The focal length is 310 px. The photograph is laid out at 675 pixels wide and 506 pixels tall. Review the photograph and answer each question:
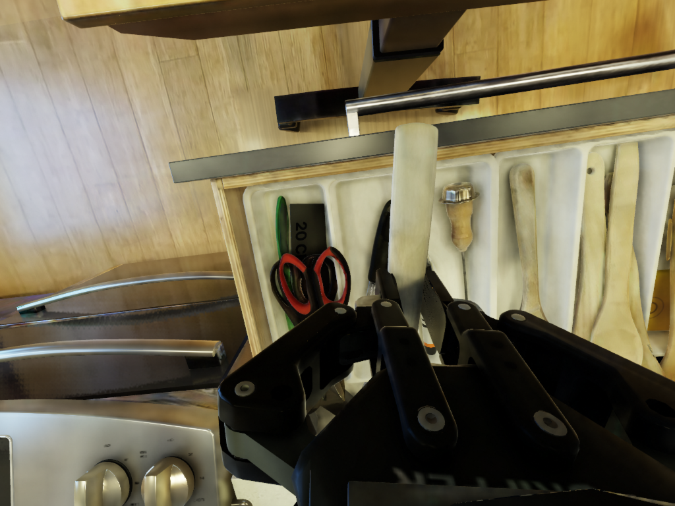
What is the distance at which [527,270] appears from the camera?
38.4 centimetres

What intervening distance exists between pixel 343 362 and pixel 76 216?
1.478 m

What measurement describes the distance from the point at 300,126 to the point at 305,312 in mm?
865

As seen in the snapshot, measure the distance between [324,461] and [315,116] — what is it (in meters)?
0.964

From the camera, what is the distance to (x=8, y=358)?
1.504 ft

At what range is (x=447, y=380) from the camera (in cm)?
8.8

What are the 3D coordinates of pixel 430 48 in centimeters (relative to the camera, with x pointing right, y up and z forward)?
(13.3, 29.2, 44.1)

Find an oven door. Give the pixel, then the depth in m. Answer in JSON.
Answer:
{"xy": [106, 295], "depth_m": 0.844}

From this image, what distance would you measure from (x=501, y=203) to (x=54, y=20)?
1460 millimetres

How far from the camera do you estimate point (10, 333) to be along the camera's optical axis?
0.693 metres

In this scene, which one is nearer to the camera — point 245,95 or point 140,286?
point 140,286

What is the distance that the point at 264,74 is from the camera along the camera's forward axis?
1035mm

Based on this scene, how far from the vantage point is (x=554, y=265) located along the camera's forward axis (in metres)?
0.396

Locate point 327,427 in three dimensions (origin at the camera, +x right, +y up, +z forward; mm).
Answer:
(-2, -43, 76)

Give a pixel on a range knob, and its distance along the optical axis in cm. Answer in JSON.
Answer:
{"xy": [173, 475], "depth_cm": 30.4}

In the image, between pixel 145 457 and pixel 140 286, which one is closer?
pixel 145 457

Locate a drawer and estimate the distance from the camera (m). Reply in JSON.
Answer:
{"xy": [229, 191], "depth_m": 0.331}

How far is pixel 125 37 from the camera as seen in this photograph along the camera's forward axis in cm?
101.6

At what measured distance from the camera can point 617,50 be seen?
984 millimetres
